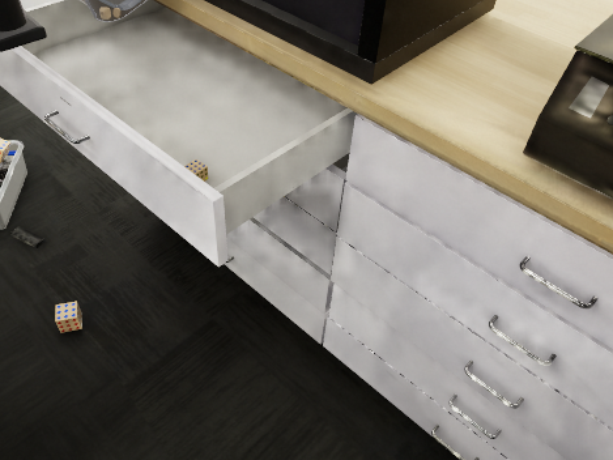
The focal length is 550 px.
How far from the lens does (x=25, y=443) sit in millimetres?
1284

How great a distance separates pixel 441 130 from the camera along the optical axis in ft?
2.664

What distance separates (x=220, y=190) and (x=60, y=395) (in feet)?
2.966

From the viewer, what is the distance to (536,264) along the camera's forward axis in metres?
0.796

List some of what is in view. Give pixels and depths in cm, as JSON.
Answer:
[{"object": "counter drawer", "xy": [399, 386], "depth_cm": 123.9}]

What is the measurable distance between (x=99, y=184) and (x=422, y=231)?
136.3cm

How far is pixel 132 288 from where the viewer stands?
1615mm

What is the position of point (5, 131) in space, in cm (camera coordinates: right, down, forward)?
(-115.6, -37.9, 208.5)

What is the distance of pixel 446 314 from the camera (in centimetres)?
97.9

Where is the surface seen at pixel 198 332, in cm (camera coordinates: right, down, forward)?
(-30.3, 28.7, 152.5)

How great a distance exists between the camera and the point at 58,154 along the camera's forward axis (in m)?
2.009

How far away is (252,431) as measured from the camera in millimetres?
1341

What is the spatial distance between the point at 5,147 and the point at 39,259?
430 mm

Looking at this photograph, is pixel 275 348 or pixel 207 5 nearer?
pixel 207 5

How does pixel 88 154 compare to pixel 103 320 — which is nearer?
pixel 88 154

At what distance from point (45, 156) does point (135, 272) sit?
68.8cm

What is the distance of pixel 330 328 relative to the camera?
1.325 m

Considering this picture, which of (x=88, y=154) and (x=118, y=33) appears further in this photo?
(x=118, y=33)
